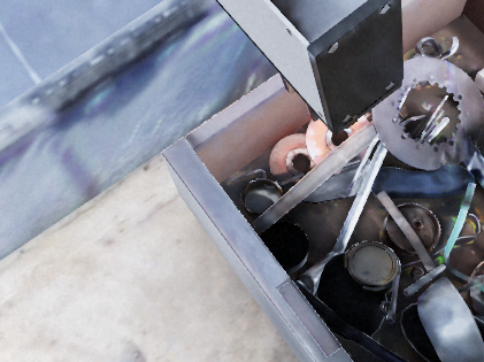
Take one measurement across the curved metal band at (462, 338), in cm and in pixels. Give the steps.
True size ≈ 3.3 cm
Edge pixels: (434, 348), (480, 333)
Apparent size = √((480 − 434)² + (348 − 333)²) = 48 px
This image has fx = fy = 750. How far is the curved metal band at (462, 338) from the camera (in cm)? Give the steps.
Distance = focal length × true size / apparent size = 750 × 3.3 / 48 = 51.6 cm
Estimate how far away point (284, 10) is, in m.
0.314
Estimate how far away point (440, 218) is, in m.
0.602
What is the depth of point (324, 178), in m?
0.606
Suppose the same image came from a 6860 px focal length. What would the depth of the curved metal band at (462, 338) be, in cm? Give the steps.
Distance = focal length × true size / apparent size = 6860 × 3.3 / 48 = 471.6 cm
